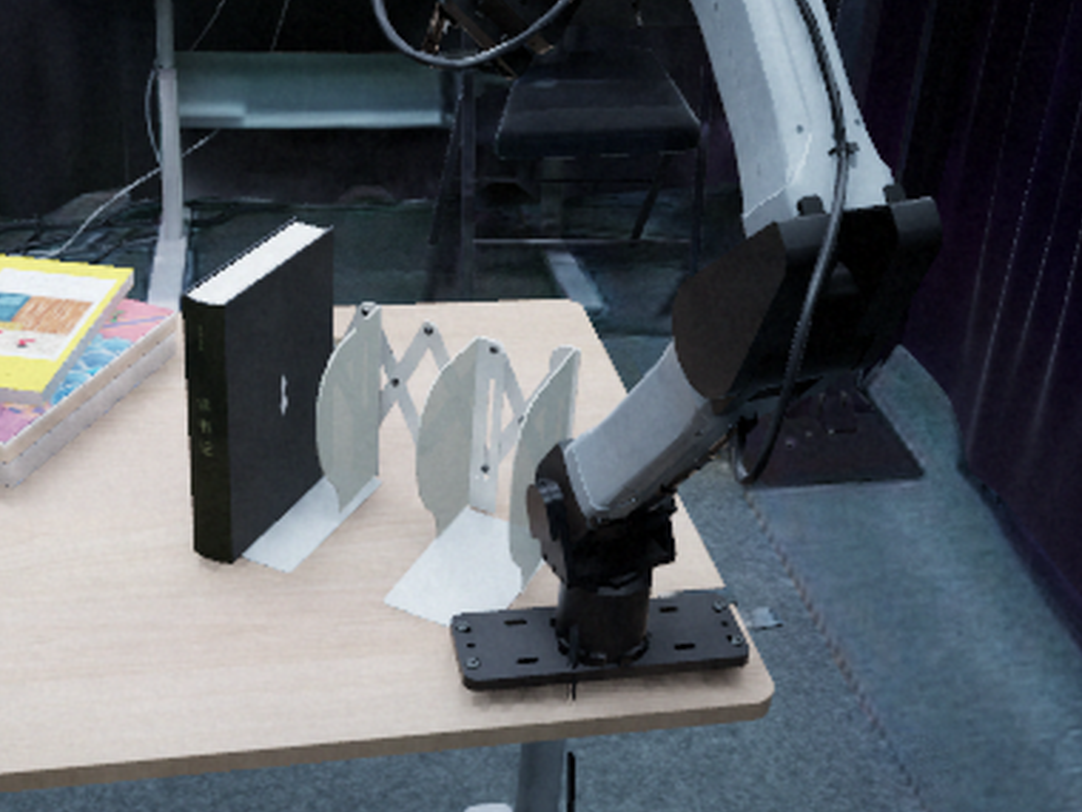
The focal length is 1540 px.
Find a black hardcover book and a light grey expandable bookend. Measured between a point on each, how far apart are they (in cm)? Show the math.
Black hardcover book: pixel (249, 480), depth ≈ 111.7 cm
Light grey expandable bookend: pixel (482, 576), depth ≈ 113.8 cm
Difference in the image plane ≈ 18.4 cm
Depth difference = 113.8 - 111.7 = 2.1 cm
Distance = √(difference in the image plane² + depth difference²) = √(18.4² + 2.1²) = 18.5 cm
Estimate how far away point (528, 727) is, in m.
1.010
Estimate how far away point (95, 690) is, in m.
1.006
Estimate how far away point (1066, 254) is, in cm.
226.1
